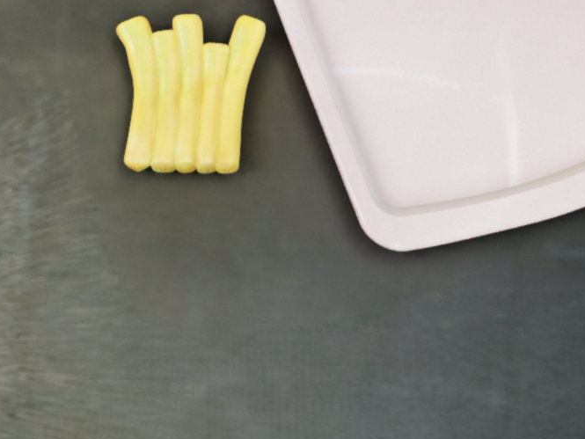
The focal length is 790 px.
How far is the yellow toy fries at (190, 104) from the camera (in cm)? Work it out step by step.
True size ≈ 5.9 cm
Edge pixels: (190, 14), (190, 172)
Size in pixels = 172 - 14 = 158 px
Distance from the camera = focal length * true size / size in pixels = 790 * 5.9 / 158 = 29.5 cm
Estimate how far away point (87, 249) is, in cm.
29.8
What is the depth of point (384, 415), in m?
0.29
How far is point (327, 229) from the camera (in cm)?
29.9
